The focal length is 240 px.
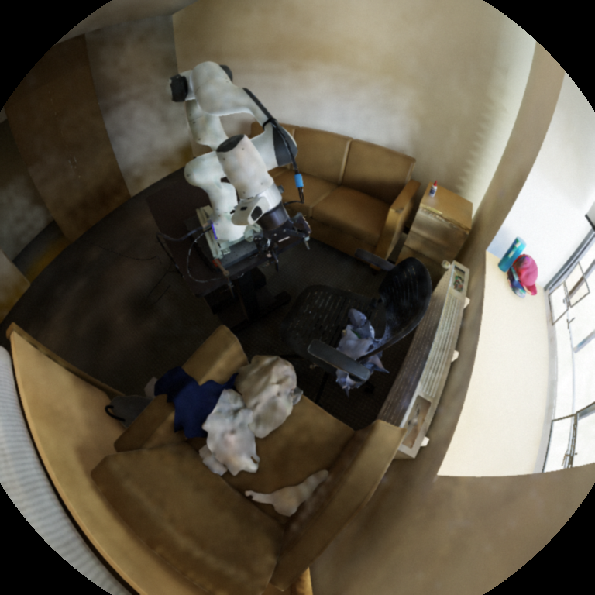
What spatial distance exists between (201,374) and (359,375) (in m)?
0.546

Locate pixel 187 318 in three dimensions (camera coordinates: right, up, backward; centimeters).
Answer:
(-83.6, -15.6, -169.9)

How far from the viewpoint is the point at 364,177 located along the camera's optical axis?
187.1 cm

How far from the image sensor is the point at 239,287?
1284 mm

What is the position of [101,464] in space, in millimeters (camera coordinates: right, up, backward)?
(-567, -484, -414)

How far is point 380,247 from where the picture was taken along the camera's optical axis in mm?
1691

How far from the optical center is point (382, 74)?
1.302 m

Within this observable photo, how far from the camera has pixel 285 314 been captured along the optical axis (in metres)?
1.738

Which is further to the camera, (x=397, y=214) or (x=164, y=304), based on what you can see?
(x=164, y=304)

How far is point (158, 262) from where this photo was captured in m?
2.043

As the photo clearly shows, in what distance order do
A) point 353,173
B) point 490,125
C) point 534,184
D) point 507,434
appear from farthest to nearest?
point 353,173, point 490,125, point 534,184, point 507,434

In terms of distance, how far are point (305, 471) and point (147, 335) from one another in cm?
148.6

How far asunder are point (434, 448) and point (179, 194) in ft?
6.240

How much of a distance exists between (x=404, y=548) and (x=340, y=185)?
2.460m

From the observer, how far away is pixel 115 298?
5.858ft

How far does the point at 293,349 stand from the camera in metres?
1.063

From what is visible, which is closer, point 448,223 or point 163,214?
point 163,214
